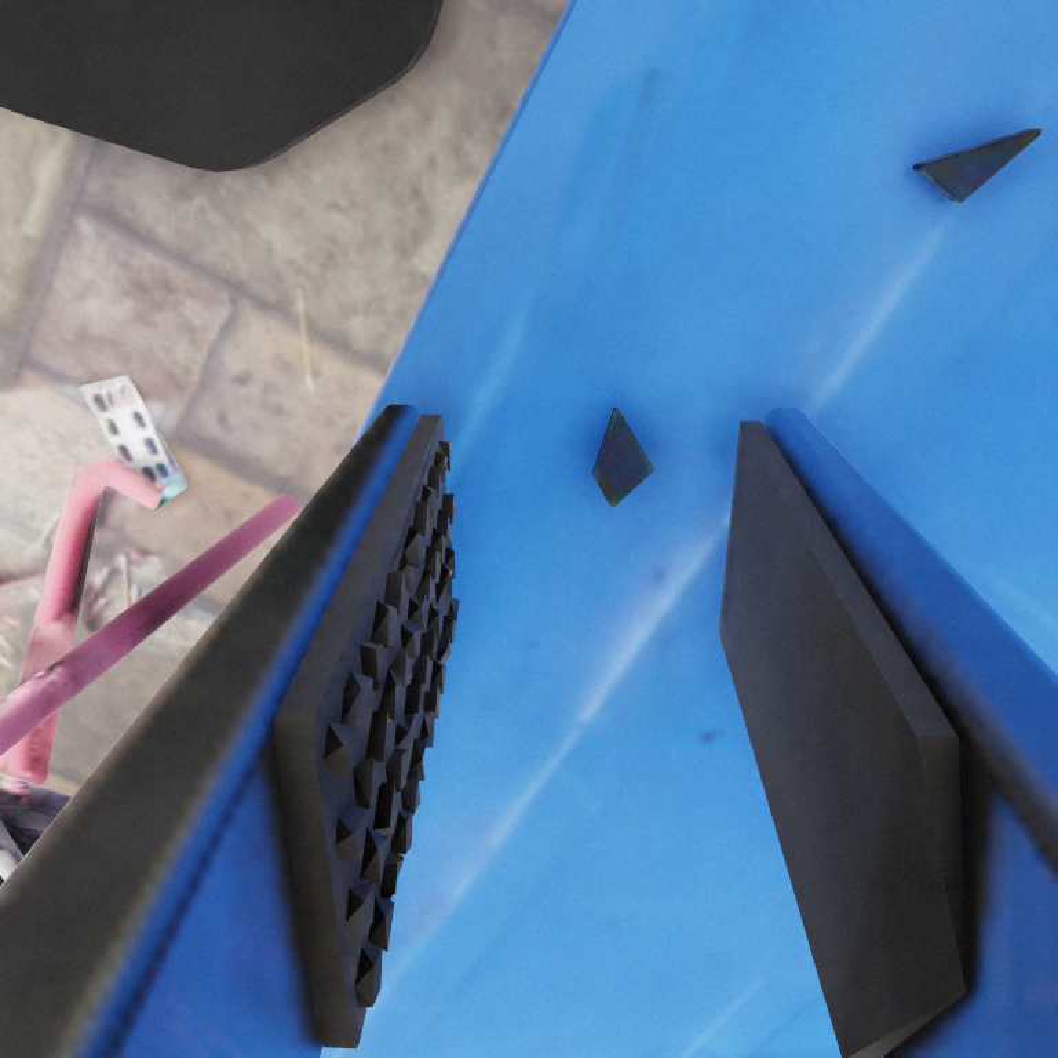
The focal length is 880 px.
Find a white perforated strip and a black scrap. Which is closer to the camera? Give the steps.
White perforated strip: at (116, 419), depth ≈ 65.4 cm
Black scrap: at (631, 460), depth ≈ 10.7 cm
Depths: 10.7 < 65.4
Closer: black scrap
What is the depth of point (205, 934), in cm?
3.5
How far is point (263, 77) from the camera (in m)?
0.529
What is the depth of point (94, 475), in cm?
63.0
